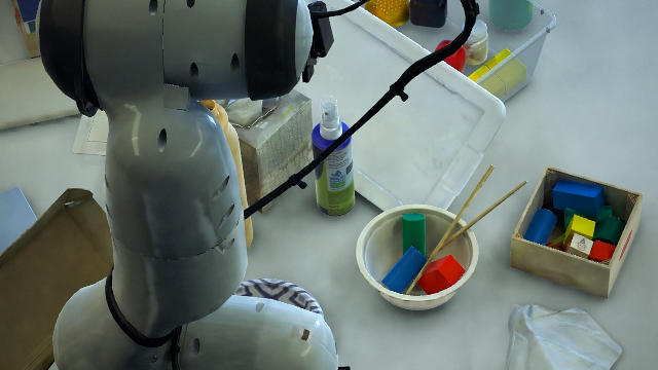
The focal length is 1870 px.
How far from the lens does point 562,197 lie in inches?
94.36

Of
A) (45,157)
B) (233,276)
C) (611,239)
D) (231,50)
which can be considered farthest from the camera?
(45,157)

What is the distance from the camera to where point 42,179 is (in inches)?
99.22

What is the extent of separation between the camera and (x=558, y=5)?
8.808 ft

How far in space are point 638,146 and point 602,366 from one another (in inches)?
14.40

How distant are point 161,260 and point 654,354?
96.7 centimetres

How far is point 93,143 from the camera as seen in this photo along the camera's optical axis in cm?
255.6

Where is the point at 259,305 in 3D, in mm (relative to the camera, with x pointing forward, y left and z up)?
(1648, 61, -106)

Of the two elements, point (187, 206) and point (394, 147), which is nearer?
point (187, 206)

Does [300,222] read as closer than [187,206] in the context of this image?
No

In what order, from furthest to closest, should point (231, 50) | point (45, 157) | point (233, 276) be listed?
1. point (45, 157)
2. point (233, 276)
3. point (231, 50)

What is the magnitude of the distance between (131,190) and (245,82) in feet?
0.402

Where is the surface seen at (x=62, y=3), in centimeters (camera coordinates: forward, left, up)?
(145.9, 20.8, 14.1)

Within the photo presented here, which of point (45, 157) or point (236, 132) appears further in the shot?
point (45, 157)

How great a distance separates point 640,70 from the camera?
259.6cm

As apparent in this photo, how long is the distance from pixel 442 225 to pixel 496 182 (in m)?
0.135

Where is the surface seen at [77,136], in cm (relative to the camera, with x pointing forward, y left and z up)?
(256.6, 34.5, 6.7)

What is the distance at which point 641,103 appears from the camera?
8.387ft

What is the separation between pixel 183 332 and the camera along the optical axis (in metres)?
1.626

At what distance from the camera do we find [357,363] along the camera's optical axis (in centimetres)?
230.3

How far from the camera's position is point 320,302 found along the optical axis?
7.761ft

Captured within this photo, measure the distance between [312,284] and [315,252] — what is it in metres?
0.051

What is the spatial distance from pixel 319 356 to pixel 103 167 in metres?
0.967
